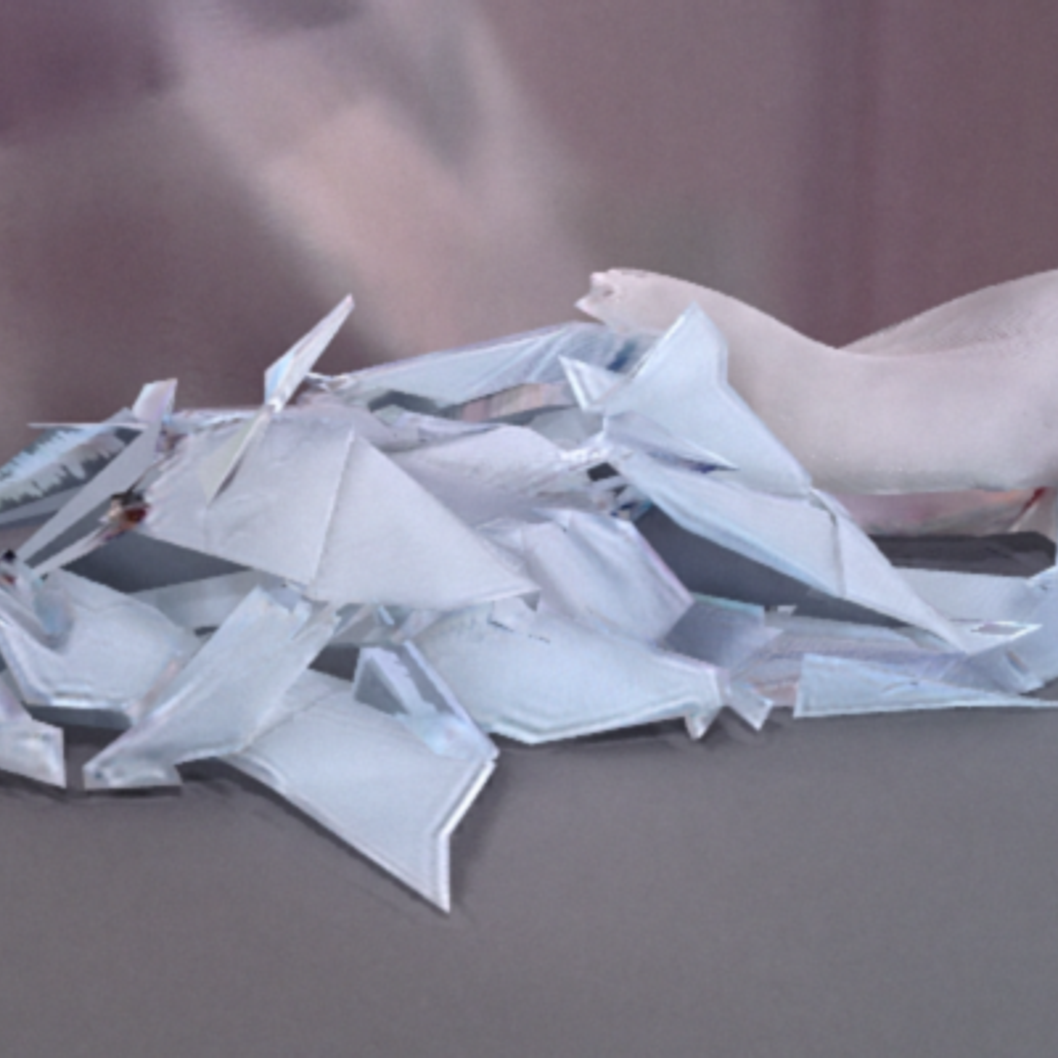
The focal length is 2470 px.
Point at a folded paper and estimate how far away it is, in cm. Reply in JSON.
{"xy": [395, 794], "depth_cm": 42.2}
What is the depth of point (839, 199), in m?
0.821
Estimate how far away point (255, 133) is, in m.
0.717
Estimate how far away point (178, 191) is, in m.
0.715
